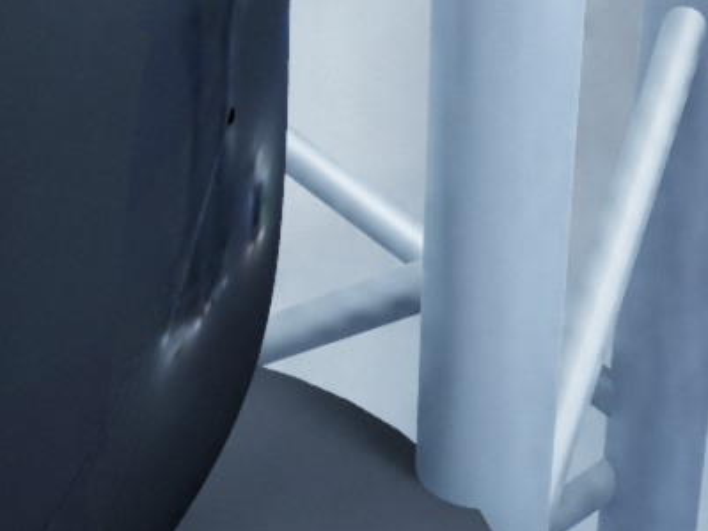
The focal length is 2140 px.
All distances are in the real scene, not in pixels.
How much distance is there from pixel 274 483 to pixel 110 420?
0.710ft

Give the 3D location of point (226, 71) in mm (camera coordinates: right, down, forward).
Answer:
(-35, -53, 578)

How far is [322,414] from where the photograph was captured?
32.28 inches

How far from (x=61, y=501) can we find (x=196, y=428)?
3.10 inches

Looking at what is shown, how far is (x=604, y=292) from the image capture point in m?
0.876

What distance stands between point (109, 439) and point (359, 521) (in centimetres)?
20.5

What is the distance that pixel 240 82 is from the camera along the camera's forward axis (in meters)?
0.590

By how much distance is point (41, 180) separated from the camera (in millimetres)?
519

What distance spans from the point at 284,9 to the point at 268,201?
2.38 inches

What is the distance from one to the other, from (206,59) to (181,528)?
0.244 metres

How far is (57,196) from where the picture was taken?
523 millimetres

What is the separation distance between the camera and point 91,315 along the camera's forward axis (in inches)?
21.54

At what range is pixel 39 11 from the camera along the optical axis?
19.89 inches

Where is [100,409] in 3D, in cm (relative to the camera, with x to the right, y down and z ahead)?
(-6.7, 3.8, 56.4)

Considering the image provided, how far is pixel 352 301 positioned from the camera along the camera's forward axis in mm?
809

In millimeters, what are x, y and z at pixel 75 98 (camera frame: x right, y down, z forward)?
(-68, -41, 516)

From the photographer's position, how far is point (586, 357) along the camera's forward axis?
87.1 centimetres
